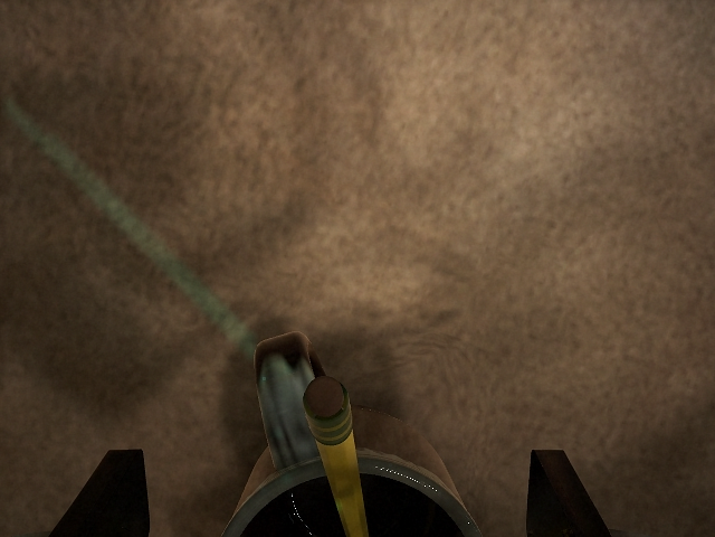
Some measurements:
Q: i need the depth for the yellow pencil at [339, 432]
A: 12.6 cm.
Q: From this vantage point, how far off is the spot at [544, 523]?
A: 14.4 cm.
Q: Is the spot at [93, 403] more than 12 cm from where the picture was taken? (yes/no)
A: Yes.
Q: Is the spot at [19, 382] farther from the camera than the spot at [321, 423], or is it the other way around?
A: The spot at [19, 382].
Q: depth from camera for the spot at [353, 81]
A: 26.3 cm.
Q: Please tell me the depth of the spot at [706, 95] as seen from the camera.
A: 26.6 cm.
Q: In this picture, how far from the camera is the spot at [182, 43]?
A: 26.0 cm.
